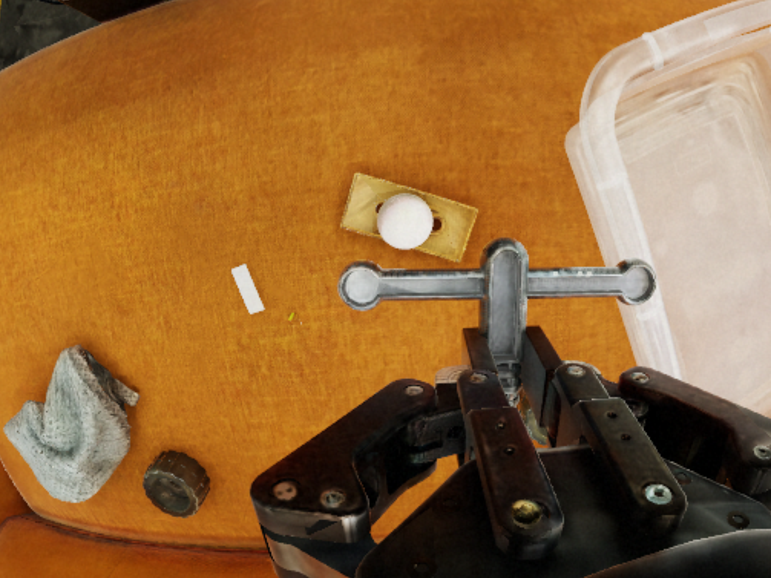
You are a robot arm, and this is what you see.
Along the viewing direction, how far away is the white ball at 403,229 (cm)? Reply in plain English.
The white ball at 403,229 lies at roughly 29 centimetres from the camera.
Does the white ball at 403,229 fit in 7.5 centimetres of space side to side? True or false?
true
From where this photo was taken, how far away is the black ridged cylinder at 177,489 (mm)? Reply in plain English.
The black ridged cylinder at 177,489 is at a depth of 362 millimetres.
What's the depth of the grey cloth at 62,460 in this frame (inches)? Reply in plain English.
The camera is separated from the grey cloth at 62,460 by 11 inches.
